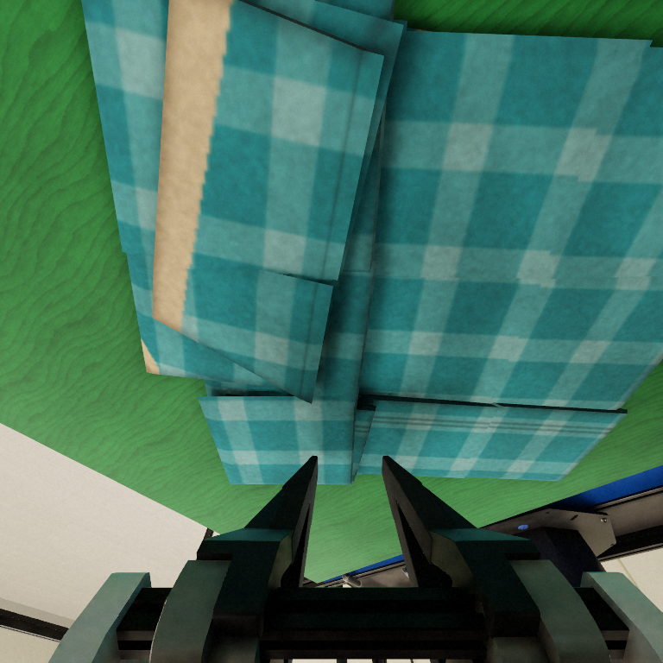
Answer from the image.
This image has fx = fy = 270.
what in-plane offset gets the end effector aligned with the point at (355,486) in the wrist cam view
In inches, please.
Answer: 0.3 inches to the right / 1.9 inches down
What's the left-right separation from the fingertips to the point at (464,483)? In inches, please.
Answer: 3.6 inches to the right
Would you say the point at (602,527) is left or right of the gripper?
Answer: Right
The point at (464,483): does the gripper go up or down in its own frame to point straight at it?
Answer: Down
